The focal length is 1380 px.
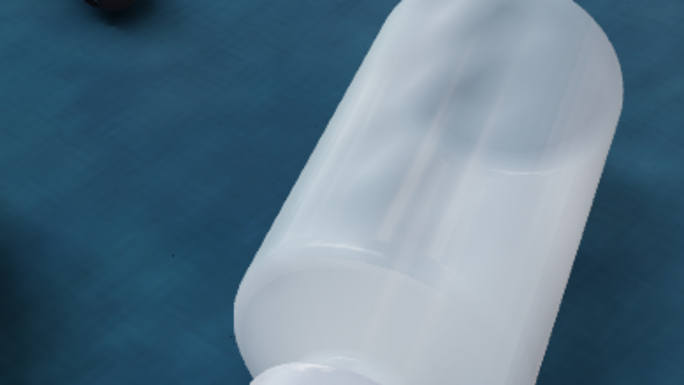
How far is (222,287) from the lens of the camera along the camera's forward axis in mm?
263

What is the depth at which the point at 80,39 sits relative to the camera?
32.9cm

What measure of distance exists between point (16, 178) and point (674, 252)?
13.5 cm

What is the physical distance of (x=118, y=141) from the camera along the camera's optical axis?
0.298 m

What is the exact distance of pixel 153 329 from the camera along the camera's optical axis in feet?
0.838

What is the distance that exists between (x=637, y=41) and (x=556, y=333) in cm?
9.4

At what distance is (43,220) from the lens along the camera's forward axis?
0.279m

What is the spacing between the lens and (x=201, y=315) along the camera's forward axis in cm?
25.8

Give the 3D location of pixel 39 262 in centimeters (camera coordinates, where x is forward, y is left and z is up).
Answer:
(27.0, 6.0, -1.4)

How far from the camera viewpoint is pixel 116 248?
272mm

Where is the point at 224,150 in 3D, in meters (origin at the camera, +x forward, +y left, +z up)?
(0.295, 0.025, 0.009)

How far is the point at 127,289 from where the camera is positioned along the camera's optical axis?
264 millimetres

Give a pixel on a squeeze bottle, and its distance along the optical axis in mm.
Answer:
(461, 210), 208 mm
